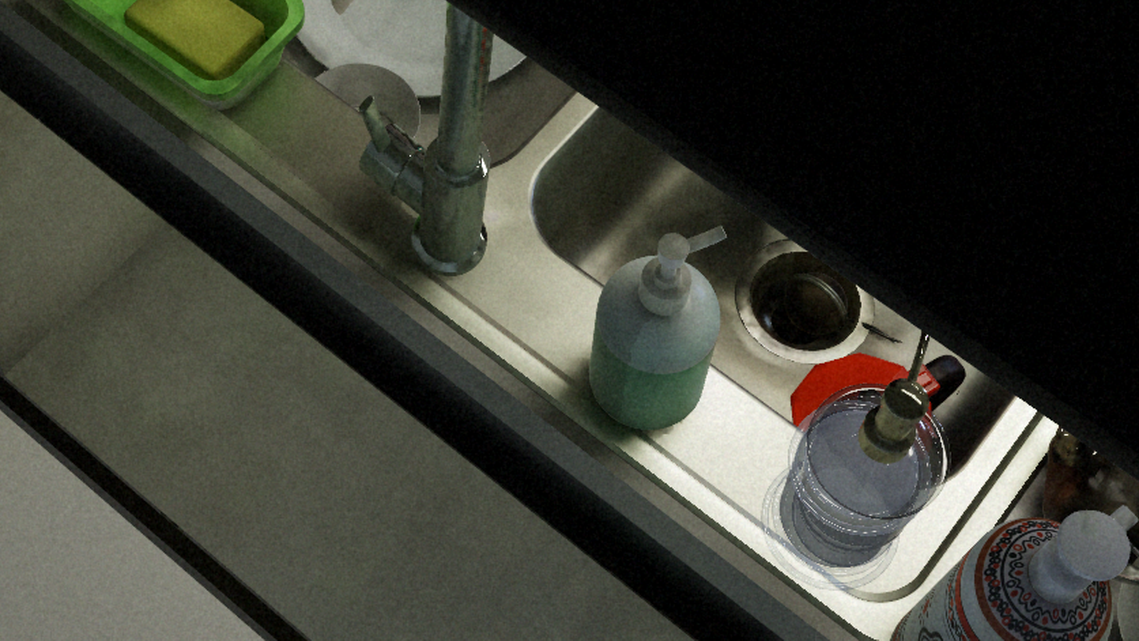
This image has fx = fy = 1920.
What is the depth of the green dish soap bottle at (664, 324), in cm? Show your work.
Physical size ≈ 7.8 cm
Opposite edges: (596, 317), (718, 331)
Apparent size = √((718 − 596)² + (331 − 317)²) = 123 px
Distance = focal length × physical size / apparent size = 1920 × 7.8 / 123 = 121.8 cm
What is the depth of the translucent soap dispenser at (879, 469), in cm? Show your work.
Physical size ≈ 8.9 cm
Opposite edges: (806, 417), (929, 504)
Apparent size = √((929 − 806)² + (504 − 417)²) = 151 px
Distance = focal length × physical size / apparent size = 1920 × 8.9 / 151 = 113.2 cm
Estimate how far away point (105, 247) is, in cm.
219.9
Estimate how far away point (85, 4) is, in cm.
140.8
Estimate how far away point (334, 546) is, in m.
2.083
